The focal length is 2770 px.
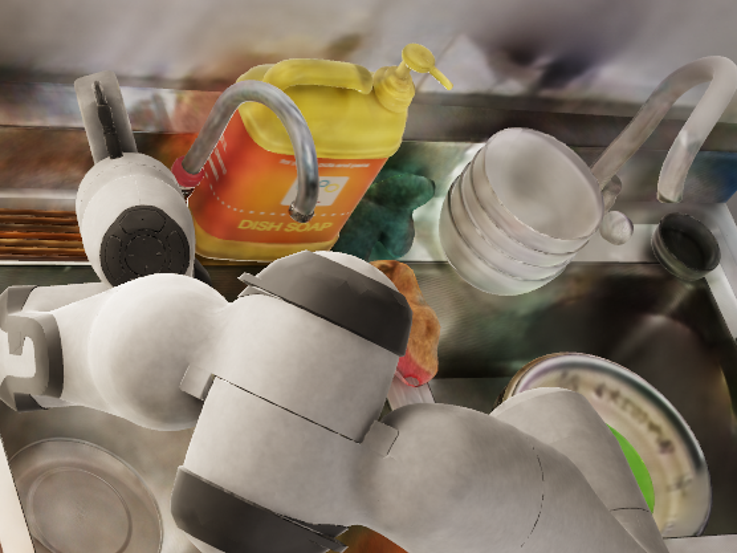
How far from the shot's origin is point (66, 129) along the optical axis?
2405 millimetres

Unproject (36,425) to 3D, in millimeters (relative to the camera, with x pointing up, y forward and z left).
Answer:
(-136, 2538, 305)

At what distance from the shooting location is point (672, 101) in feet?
8.66

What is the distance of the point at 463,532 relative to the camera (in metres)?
1.82

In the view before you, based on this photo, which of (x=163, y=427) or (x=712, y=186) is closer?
(x=163, y=427)

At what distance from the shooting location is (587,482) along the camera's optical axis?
195.0 cm

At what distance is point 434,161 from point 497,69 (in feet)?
0.35

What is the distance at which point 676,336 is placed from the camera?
287.6cm

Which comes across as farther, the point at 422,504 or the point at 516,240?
the point at 516,240

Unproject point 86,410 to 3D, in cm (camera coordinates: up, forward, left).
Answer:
(-12.4, 256.2, 26.1)

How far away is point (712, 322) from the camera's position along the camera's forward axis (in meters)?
2.83

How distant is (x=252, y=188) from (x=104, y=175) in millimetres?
261

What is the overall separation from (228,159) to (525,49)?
1.116ft

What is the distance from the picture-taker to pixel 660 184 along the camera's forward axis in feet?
8.10

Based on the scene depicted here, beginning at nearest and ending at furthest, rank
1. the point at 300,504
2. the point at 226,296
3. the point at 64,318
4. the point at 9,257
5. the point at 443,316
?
the point at 300,504
the point at 64,318
the point at 9,257
the point at 226,296
the point at 443,316

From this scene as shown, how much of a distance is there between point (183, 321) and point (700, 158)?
1088mm

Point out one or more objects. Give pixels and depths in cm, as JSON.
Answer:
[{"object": "white tap", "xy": [704, 68], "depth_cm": 256.2}, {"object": "white bowls", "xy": [525, 171], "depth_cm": 267.7}, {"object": "tap spout", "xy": [218, 122], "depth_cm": 239.4}]

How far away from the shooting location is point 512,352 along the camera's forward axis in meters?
2.87
